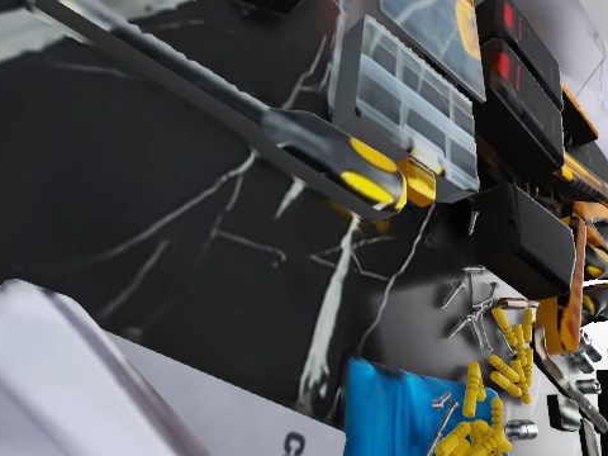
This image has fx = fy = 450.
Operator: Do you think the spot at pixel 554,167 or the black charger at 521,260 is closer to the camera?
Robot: The black charger at 521,260.
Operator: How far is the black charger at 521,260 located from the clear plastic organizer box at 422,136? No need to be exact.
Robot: 0.09m.
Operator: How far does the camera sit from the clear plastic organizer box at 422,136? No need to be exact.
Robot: 0.22m.
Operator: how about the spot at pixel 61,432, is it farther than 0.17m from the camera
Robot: No.
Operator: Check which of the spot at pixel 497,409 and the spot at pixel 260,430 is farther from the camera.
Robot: The spot at pixel 497,409.
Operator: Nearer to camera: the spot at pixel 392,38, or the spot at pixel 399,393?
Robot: The spot at pixel 399,393.
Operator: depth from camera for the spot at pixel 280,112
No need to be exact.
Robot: 0.17m.
